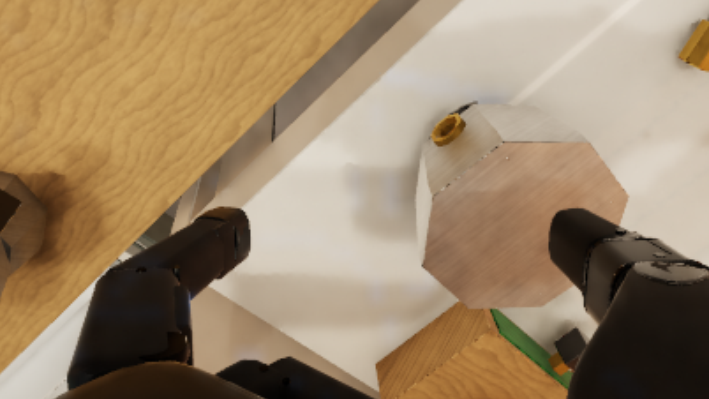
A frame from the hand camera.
Q: Who's farther from the camera here, point [635, 228] or point [595, 66]?
A) point [595, 66]
B) point [635, 228]
A: B
Q: Next, the distance between point [394, 209] and point [170, 126].
A) 4.2 centimeters
B) 7.3 centimeters
C) 12.8 centimeters
A: C
Q: Tell me the distance from the viewpoint to point [394, 209].
A) 9.6 centimeters
B) 28.0 centimeters
C) 47.8 centimeters
D) 16.4 centimeters
A: B
Q: Estimate the camera's range to point [327, 225].
A) 17.4 centimeters
B) 28.1 centimeters
C) 45.4 centimeters
A: B
Q: Let me know the depth of point [170, 126].
A) 15.9 centimeters
B) 31.6 centimeters
C) 4.1 centimeters
D) 8.1 centimeters
A: B
Q: does point [672, 184] sit further than 14 centimeters away from the lens
A) Yes
B) No
A: A
Q: Camera-to-point [401, 361] range?
A) 10.1 centimeters
B) 56.7 centimeters
C) 31.9 centimeters
D) 17.9 centimeters
A: C
